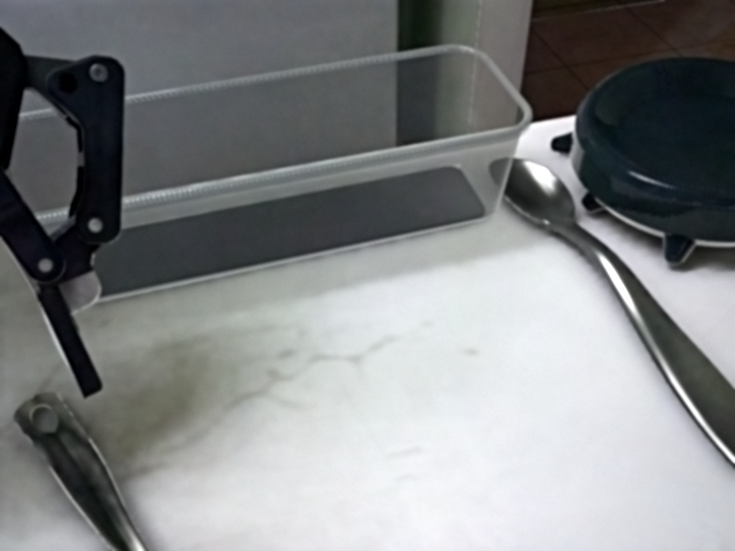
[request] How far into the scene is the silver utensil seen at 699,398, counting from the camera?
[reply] 12.0 in
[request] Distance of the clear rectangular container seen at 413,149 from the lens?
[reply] 12.8 in
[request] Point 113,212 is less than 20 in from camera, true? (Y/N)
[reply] Y
